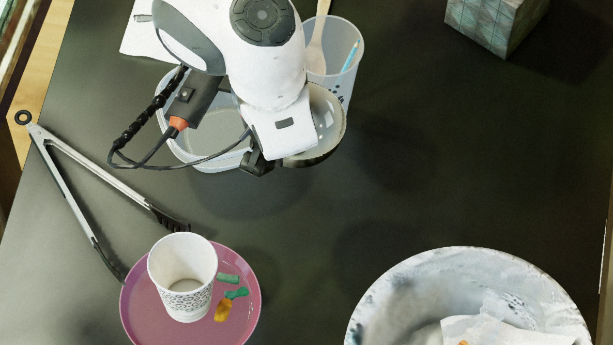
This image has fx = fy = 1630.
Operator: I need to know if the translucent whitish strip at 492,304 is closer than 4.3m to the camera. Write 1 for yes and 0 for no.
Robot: 1
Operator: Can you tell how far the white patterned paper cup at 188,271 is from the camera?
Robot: 2.13m
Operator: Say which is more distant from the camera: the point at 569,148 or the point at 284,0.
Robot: the point at 569,148
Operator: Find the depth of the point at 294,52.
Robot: 1.73m
